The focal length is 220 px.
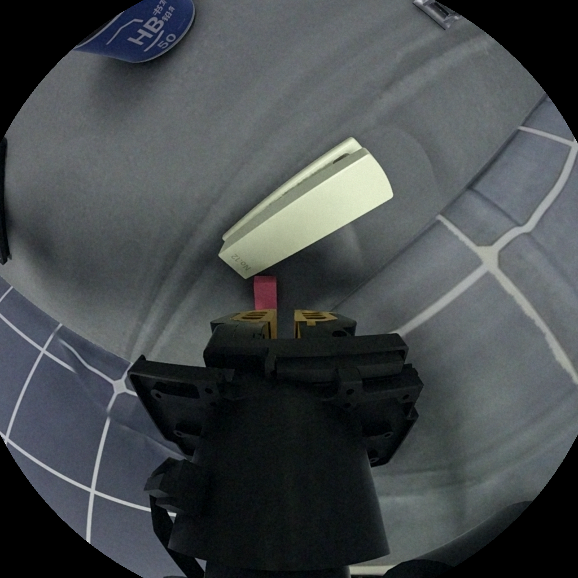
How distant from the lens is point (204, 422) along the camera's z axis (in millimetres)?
61

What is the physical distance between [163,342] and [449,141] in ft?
1.214

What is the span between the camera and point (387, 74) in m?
0.088

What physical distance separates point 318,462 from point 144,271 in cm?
21.3

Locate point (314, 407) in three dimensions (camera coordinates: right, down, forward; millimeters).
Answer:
(7, 32, 54)

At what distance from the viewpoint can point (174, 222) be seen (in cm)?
15.6

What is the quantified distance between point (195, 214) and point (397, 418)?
0.177 metres

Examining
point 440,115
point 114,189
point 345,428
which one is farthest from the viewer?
point 114,189

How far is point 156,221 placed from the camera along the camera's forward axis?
0.153 metres

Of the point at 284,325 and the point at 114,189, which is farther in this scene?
the point at 284,325

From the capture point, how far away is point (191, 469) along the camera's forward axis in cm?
3.4

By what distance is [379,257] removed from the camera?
183 millimetres

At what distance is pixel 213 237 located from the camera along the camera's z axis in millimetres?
167

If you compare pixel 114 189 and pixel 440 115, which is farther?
pixel 114 189

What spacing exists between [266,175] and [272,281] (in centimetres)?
8.6

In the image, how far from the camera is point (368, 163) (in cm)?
8.9

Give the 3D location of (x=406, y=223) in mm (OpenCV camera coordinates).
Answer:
(98, -55, 162)
